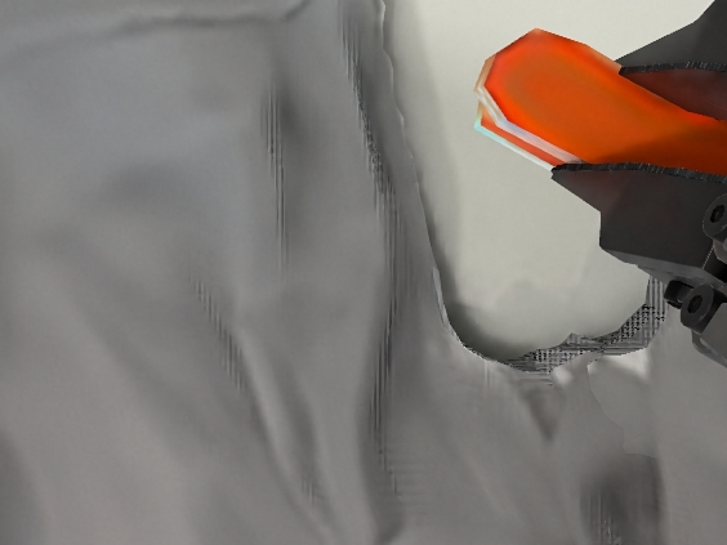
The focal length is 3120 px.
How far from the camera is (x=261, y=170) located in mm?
665

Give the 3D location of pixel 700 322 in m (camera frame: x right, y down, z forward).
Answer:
(0.043, 0.006, 0.396)

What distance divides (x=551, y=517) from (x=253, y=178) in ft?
0.320

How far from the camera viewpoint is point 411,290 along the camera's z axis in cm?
67.9

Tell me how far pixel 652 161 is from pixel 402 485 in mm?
196

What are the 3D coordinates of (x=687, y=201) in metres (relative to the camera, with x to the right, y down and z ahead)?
(0.044, -0.010, 0.420)

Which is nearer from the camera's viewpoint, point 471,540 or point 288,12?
point 471,540

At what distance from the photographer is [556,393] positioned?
65.2cm

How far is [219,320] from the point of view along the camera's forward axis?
26.05 inches

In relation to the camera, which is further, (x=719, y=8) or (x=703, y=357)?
(x=703, y=357)

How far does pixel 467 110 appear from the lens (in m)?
0.703

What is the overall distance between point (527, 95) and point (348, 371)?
205mm

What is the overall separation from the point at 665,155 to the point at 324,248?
21.3cm

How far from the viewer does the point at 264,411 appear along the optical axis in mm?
654

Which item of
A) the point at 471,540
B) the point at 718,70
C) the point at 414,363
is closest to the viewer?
the point at 718,70

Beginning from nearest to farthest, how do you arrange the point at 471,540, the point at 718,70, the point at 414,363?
1. the point at 718,70
2. the point at 471,540
3. the point at 414,363

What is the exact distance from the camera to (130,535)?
2.102 ft

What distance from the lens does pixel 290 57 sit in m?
0.686

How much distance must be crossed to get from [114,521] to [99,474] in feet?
0.039

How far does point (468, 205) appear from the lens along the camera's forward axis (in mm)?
697

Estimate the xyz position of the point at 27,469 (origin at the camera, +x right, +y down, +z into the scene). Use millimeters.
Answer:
(-71, 42, 658)

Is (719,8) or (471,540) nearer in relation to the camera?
(719,8)
